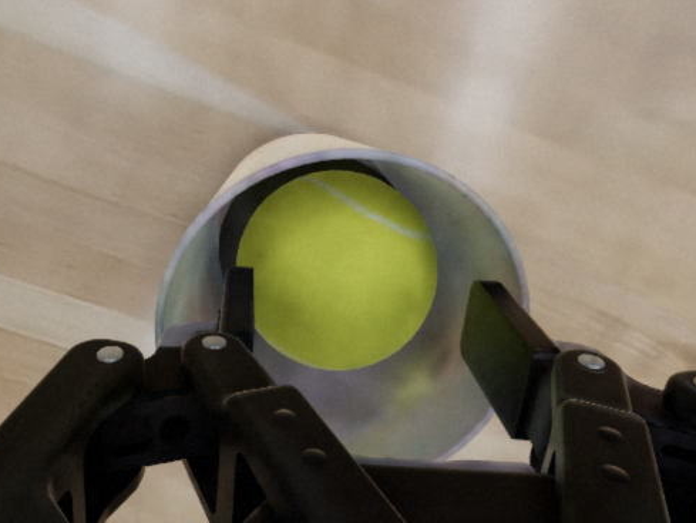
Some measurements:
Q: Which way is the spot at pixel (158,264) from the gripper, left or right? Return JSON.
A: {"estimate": "left"}
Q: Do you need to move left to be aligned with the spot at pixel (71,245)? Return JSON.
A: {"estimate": true}
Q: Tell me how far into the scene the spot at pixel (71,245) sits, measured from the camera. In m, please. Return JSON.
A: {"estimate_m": 0.286}
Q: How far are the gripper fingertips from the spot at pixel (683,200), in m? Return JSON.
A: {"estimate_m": 0.201}
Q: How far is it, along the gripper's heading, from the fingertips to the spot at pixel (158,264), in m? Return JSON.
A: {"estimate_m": 0.115}
